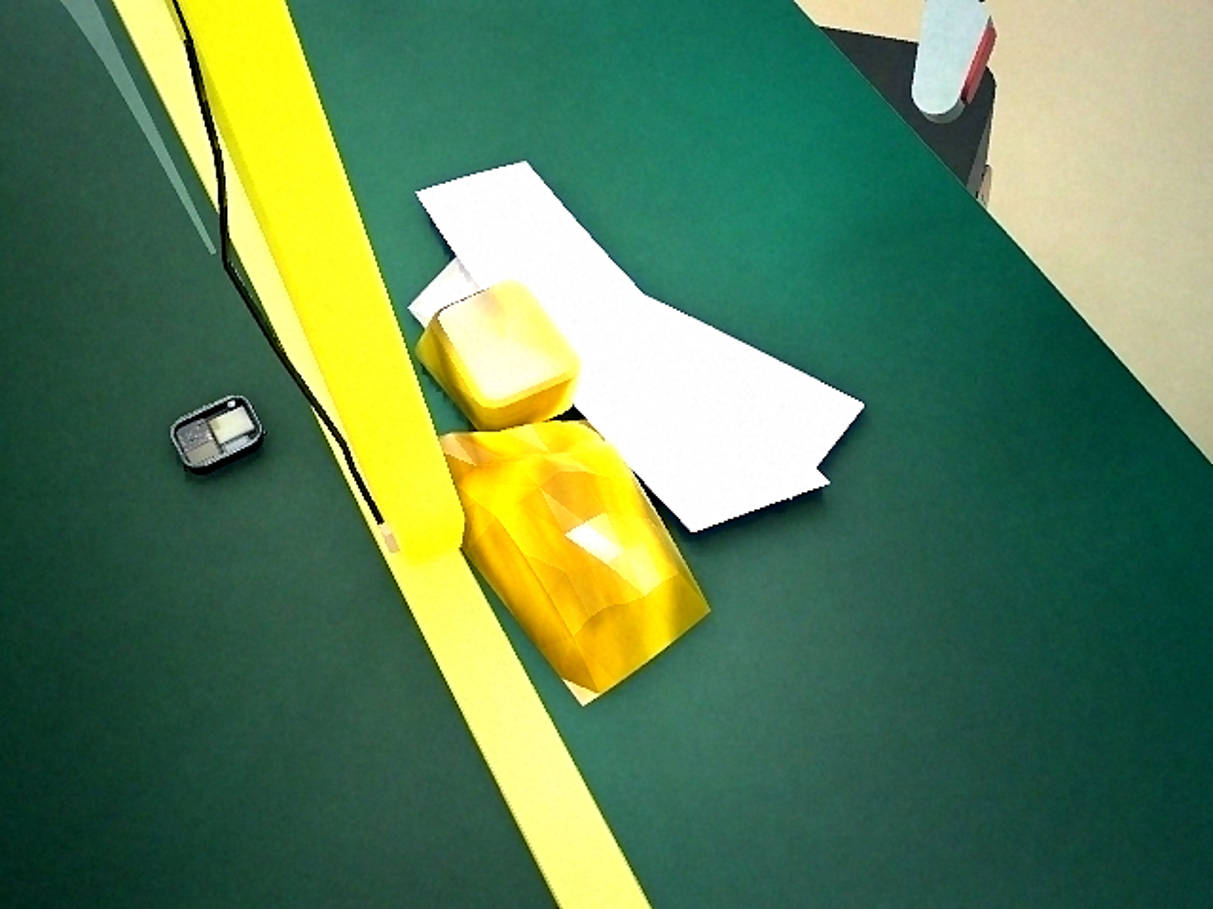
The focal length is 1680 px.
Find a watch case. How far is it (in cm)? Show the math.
Pixel: (209, 445)
Edge pixels: (178, 453), (256, 416)
Apparent span = √((256 - 178)² + (453 - 416)²) = 86 px
True span ≈ 4.4 cm
Distance = focal length · true span / apparent span = 1680 · 4.4 / 86 = 86.0 cm
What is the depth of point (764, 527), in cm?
82.4
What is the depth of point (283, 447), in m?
0.88
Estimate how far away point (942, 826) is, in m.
0.72
